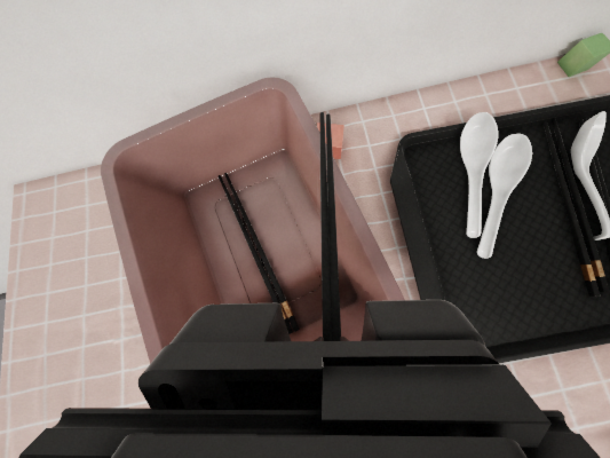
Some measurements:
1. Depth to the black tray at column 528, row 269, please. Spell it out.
Two hundred forty-three millimetres.
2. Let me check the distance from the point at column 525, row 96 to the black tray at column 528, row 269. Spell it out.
Two hundred fifty-six millimetres.
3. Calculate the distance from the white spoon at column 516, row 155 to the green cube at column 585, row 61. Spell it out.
One hundred seventy-seven millimetres.
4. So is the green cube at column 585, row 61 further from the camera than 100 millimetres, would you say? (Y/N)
Y.
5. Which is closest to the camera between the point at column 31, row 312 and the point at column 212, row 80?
The point at column 212, row 80.
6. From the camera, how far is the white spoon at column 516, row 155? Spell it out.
Two hundred fifty-four millimetres.
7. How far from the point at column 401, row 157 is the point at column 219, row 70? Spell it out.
Two hundred thirty-five millimetres.
